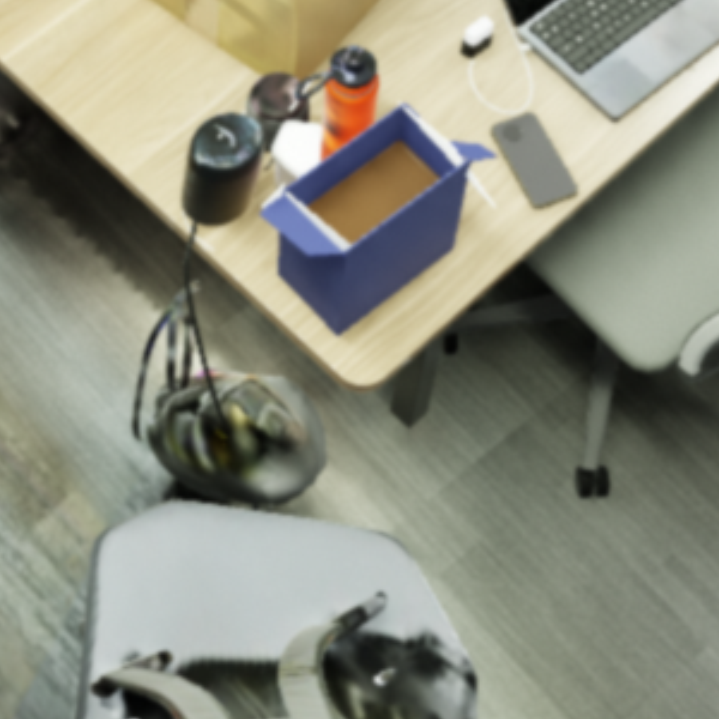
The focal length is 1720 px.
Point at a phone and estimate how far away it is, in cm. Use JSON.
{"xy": [533, 140], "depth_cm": 254.3}
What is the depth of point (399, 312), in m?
2.42
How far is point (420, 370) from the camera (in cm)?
287.1
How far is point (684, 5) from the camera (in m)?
2.64
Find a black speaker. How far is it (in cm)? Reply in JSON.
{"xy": [231, 144], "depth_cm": 235.7}
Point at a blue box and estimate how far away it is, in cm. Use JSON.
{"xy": [389, 224], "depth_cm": 222.5}
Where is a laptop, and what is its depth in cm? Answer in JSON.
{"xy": [657, 13], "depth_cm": 263.7}
